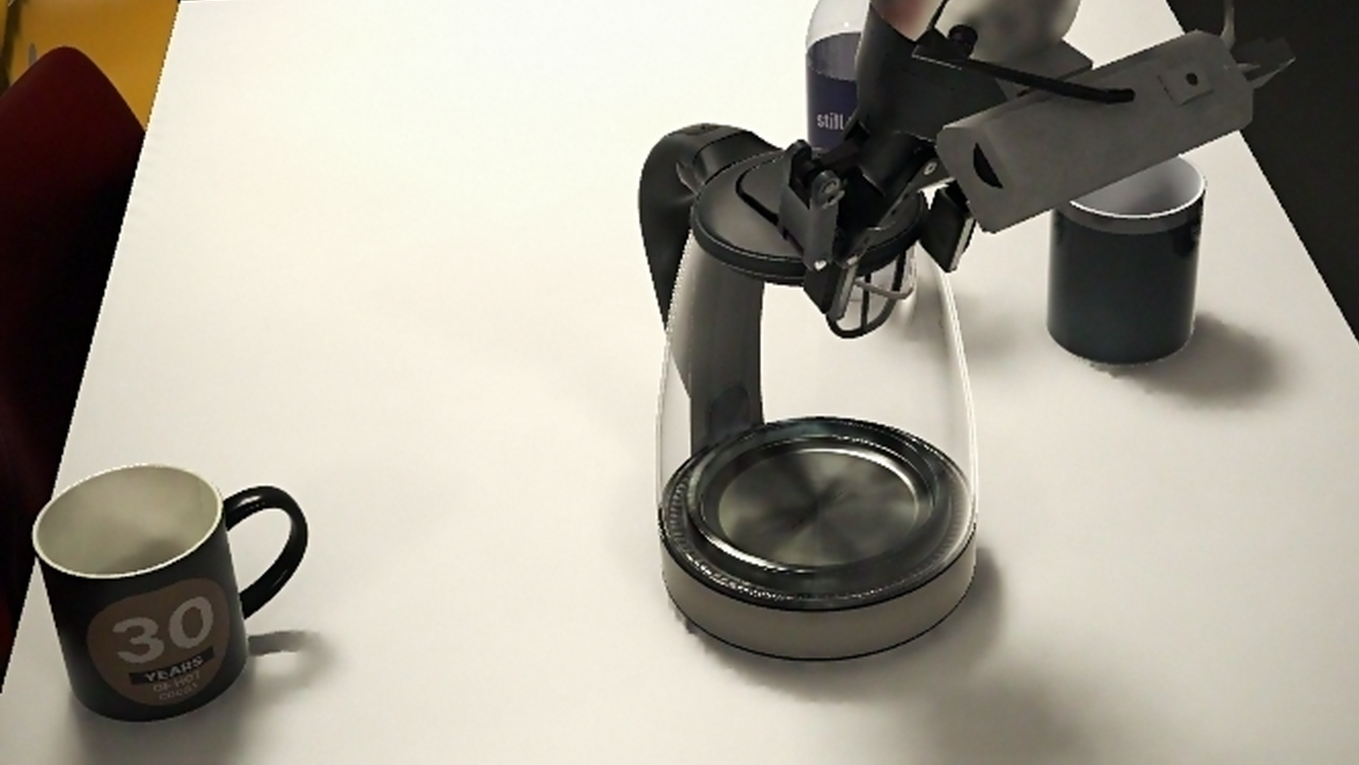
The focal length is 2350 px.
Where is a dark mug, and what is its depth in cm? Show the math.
Position in the image: (162, 614)
Edge pixels: (53, 616), (305, 550)
Size in pixels = √((305 - 53)² + (616 - 550)²) = 260 px
Actual size ≈ 12.5 cm
Depth = focal length × actual size / size in pixels = 2350 × 12.5 / 260 = 113.0 cm
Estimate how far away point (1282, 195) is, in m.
2.971
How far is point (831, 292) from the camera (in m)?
1.033
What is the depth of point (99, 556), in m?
1.162
